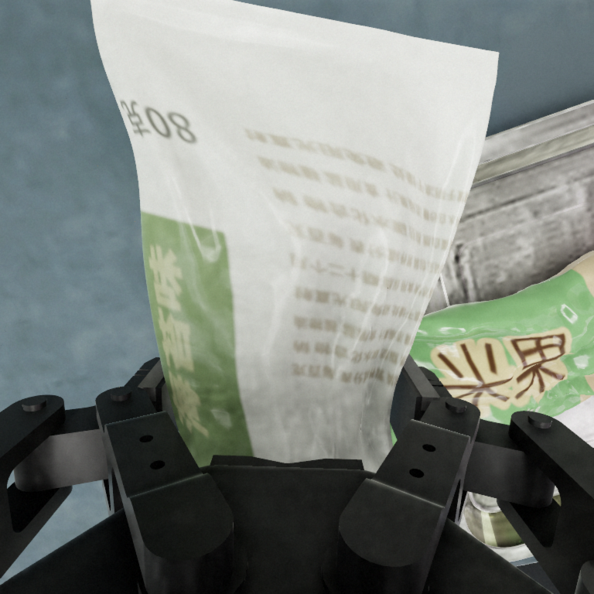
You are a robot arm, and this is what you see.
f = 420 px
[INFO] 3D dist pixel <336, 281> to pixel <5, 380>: 23.9 centimetres
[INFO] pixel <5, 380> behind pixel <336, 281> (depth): 14.2 centimetres
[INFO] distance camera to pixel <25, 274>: 23.5 centimetres
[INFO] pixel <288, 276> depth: 10.1 centimetres
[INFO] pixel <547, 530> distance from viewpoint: 9.4 centimetres
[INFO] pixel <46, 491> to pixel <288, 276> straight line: 7.7 centimetres
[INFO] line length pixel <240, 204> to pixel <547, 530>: 10.2 centimetres
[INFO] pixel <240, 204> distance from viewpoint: 10.1 centimetres
